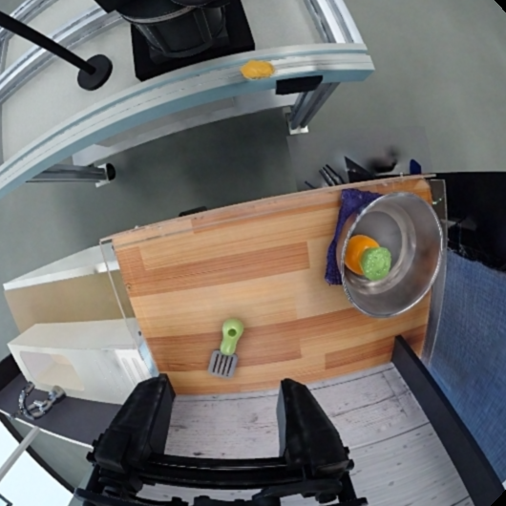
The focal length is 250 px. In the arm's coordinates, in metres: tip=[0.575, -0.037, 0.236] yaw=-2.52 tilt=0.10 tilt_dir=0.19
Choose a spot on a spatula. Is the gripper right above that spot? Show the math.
Spatula: at (229, 333)
Where the gripper would land: (243, 277)
Offset right in the image ≈ -0.013 m
Offset up in the image ≈ -0.062 m
Image right, in the arm's axes = (cos(yaw), sin(yaw)) = (cos(-2.52), sin(-2.52)) = (-0.813, -0.582)
Image up, in the arm's axes = (-sin(yaw), cos(yaw)) = (0.582, -0.813)
Move = offset right × image right + offset up × image up = -0.013 × (-0.813, -0.582) + (-0.062) × (0.582, -0.813) = (-0.026, 0.058) m
Goal = tip + move = (0.575, -0.037) + (-0.026, 0.058) = (0.549, 0.021) m
Distance to move = √((-0.026)² + 0.058²) = 0.064 m
Lined up (within 0.02 m)? 0.064 ≥ 0.02, so no
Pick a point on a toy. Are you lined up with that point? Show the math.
Toy: at (365, 263)
Where the gripper would land: (243, 277)
Offset right in the image ≈ 0.110 m
Offset up in the image ≈ 0.035 m
Image right, in the arm's axes = (cos(yaw), sin(yaw)) = (cos(-2.52), sin(-2.52)) = (-0.813, -0.582)
Image up, in the arm's axes = (-sin(yaw), cos(yaw)) = (0.582, -0.813)
Move = offset right × image right + offset up × image up = 0.110 × (-0.813, -0.582) + 0.035 × (0.582, -0.813) = (-0.069, -0.092) m
Goal = tip + move = (0.575, -0.037) + (-0.069, -0.092) = (0.506, -0.129) m
Distance to move = √((-0.069)² + (-0.092)²) = 0.115 m
Lined up (within 0.02 m)? 0.115 ≥ 0.02, so no
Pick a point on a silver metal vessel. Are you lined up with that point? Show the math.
Silver metal vessel: at (402, 232)
Where the gripper would land: (243, 277)
Offset right in the image ≈ 0.177 m
Offset up in the image ≈ 0.059 m
Image right, in the arm's axes = (cos(yaw), sin(yaw)) = (cos(-2.52), sin(-2.52)) = (-0.813, -0.582)
Image up, in the arm's axes = (-sin(yaw), cos(yaw)) = (0.582, -0.813)
Move = offset right × image right + offset up × image up = 0.177 × (-0.813, -0.582) + 0.059 × (0.582, -0.813) = (-0.110, -0.151) m
Goal = tip + move = (0.575, -0.037) + (-0.110, -0.151) = (0.465, -0.188) m
Distance to move = √((-0.110)² + (-0.151)²) = 0.187 m
Lined up (within 0.02 m)? 0.187 ≥ 0.02, so no
